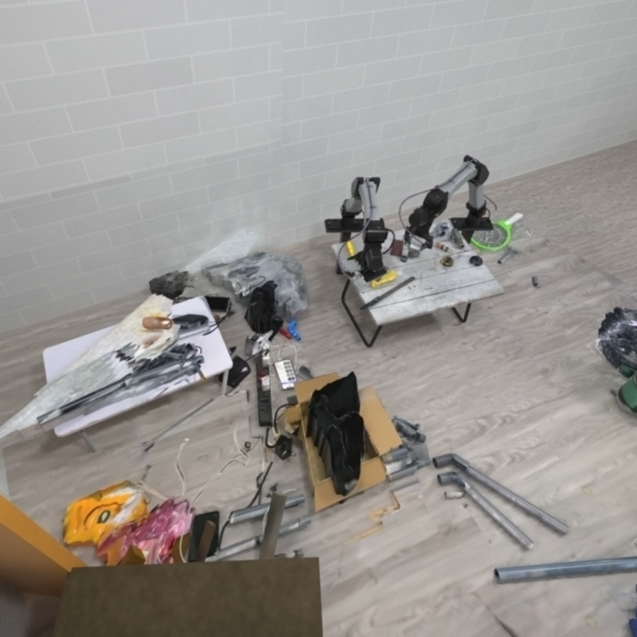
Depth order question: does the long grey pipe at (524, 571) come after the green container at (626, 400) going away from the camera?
No

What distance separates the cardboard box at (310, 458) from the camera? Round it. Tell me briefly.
1.9 metres from the camera.

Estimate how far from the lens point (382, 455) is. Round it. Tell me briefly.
I'd estimate 1.9 metres.

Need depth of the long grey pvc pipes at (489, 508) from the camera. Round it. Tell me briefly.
Somewhere near 1.8 metres.

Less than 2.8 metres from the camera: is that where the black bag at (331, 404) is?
Yes

